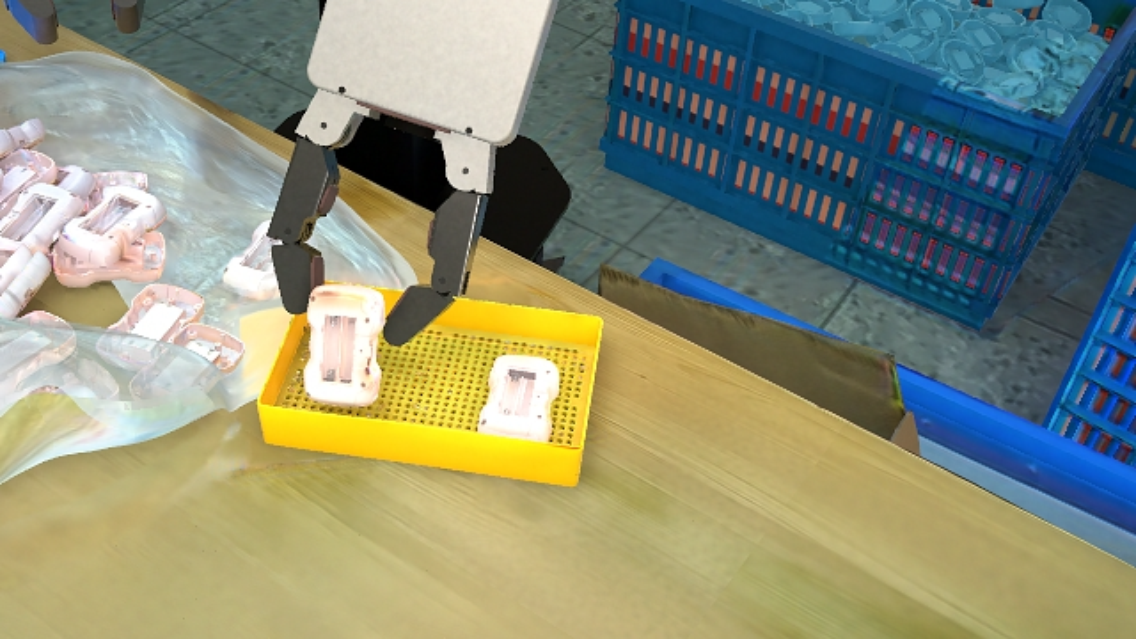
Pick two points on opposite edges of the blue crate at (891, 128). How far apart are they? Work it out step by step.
Actual size ≈ 89.9 cm
Edges: (603, 165), (1084, 165)
Apparent size = 1084 - 603 = 481 px
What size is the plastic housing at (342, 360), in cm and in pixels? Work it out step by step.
Actual size ≈ 8.9 cm
Edges: (340, 406), (347, 284)
Apparent size = √((347 - 340)² + (406 - 284)²) = 122 px
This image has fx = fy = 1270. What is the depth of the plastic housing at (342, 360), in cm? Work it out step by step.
Distance = focal length × actual size / apparent size = 1270 × 8.9 / 122 = 92.6 cm
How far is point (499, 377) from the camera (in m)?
0.981
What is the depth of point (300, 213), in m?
0.918
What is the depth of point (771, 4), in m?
2.399
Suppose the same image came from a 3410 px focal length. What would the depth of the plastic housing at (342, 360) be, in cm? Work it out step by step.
Distance = focal length × actual size / apparent size = 3410 × 8.9 / 122 = 248.8 cm
